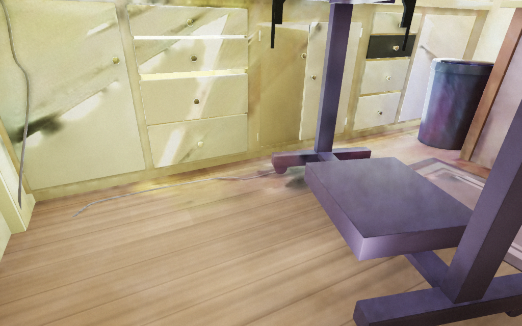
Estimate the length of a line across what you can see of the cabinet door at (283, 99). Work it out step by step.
Actual span: about 64.9 cm
Opposite edges: (282, 142), (285, 24)
Apparent span = sqrt((285 - 282)^2 + (142 - 24)^2) = 118 px
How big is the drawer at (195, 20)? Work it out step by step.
Actual span: about 50.7 cm
Opposite edges: (129, 20), (247, 20)
Apparent span = 247 - 129 = 118 px
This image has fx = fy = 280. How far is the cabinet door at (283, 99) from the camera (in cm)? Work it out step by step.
Depth = focal length * actual span / apparent span = 280 * 64.9 / 118 = 154.0 cm
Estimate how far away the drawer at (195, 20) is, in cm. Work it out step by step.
Depth = focal length * actual span / apparent span = 280 * 50.7 / 118 = 120.3 cm
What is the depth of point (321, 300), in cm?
90.0
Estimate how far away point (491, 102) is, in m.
1.641
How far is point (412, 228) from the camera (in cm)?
85.5
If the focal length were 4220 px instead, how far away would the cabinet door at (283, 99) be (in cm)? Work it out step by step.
Depth = focal length * actual span / apparent span = 4220 * 64.9 / 118 = 2321.0 cm
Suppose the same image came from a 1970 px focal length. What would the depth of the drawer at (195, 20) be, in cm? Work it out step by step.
Depth = focal length * actual span / apparent span = 1970 * 50.7 / 118 = 846.4 cm
